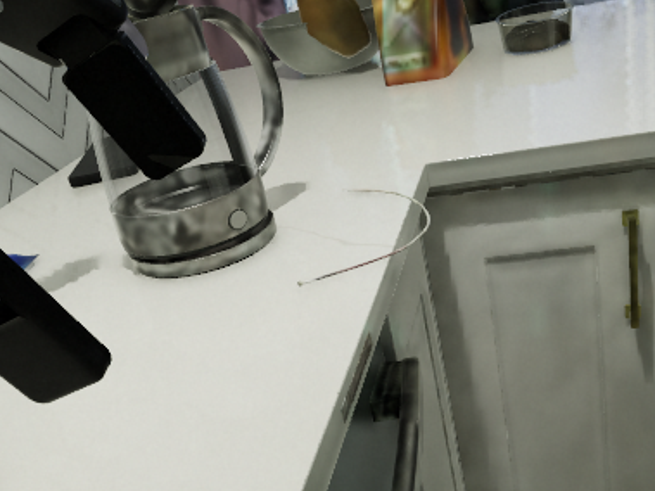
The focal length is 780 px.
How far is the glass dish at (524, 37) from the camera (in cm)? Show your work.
Real size ≈ 12.1 cm
Edge pixels: (499, 35), (571, 21)
Size in the image = √((571 − 499)² + (35 − 21)²) = 73 px
Distance from the camera = focal length × real size ÷ size in the image = 780 × 12.1 ÷ 73 = 129.3 cm
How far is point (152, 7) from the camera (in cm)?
72.1
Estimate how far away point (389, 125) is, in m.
1.116
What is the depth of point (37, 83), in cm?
124.6
